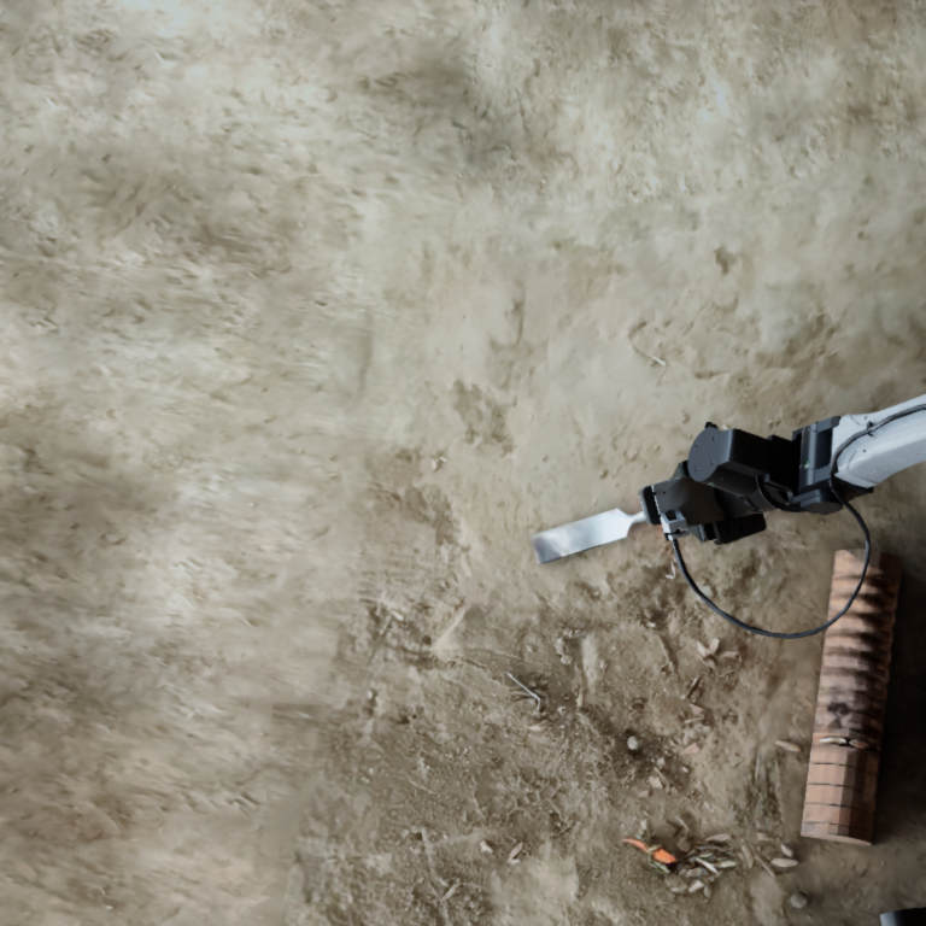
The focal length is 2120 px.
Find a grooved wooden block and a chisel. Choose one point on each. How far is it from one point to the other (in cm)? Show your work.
Grooved wooden block: pixel (843, 804), depth ≈ 218.7 cm
Chisel: pixel (562, 546), depth ≈ 234.6 cm
Difference in the image plane ≈ 38.3 cm
Depth difference = 234.6 − 218.7 = 15.9 cm
Distance = √(difference in the image plane² + depth difference²) = √(38.3² + 15.9²) = 41.5 cm
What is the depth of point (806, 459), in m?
2.099
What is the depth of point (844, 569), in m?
2.288
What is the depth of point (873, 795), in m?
2.198
